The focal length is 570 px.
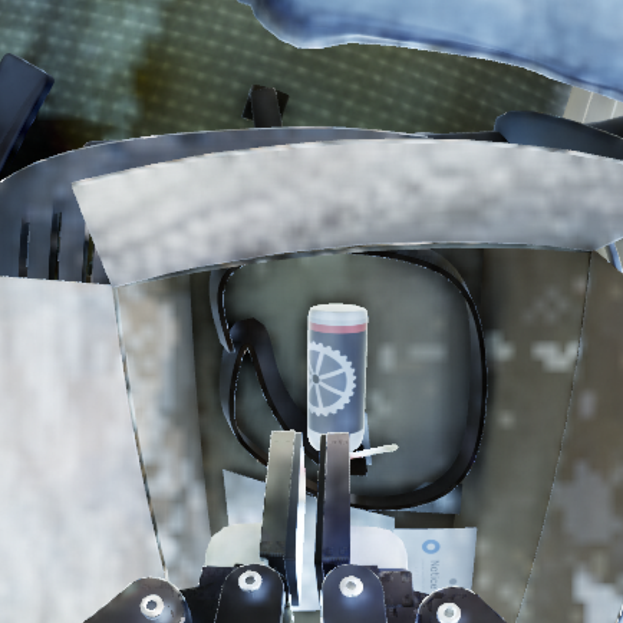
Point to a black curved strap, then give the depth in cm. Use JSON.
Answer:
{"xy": [249, 339], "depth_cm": 36.1}

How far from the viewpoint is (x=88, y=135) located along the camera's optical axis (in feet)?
2.549

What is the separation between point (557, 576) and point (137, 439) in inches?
9.29

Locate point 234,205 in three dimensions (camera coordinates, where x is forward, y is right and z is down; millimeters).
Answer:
(174, -24, -33)

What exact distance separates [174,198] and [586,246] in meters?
0.187

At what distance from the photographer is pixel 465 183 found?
6.96 inches

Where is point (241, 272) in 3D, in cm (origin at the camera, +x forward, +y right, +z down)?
(37.7, -4.7, -2.6)

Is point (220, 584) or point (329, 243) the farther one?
point (329, 243)

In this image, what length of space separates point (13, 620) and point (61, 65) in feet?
2.501

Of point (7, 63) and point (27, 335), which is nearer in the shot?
point (27, 335)

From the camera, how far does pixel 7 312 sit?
0.715 ft

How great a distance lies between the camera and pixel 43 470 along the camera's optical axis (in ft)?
0.782

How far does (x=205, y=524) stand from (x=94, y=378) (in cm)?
22.3

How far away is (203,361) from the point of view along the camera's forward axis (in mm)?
392

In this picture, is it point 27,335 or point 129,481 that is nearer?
point 27,335

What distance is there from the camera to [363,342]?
0.362 meters

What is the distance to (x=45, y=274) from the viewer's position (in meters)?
0.373

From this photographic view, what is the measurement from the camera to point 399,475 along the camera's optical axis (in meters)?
0.426
